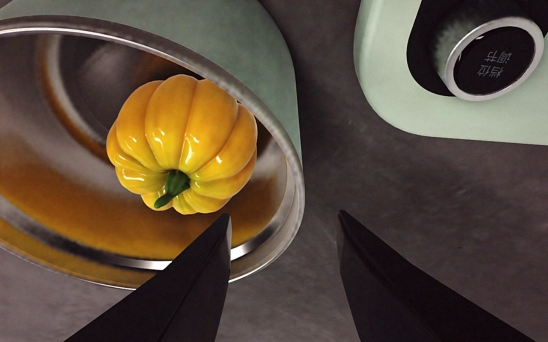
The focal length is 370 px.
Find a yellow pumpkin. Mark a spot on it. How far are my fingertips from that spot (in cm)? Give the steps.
Where the fingertips would meet: at (284, 216), depth ≈ 13.4 cm
Yellow pumpkin: at (162, 129), depth ≈ 18.0 cm
Forward = object depth - fingertip depth = 18.0 - 13.4 = 4.6 cm
Right of the fingertips ≈ -5.7 cm
Down from the fingertips ≈ -3.6 cm
Distance = sqrt(forward^2 + right^2 + down^2) = sqrt(4.6^2 + (-5.7)^2 + (-3.6)^2) = 8.2 cm
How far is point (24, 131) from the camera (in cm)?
20.4
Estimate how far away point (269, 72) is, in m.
0.152
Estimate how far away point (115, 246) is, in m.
0.223
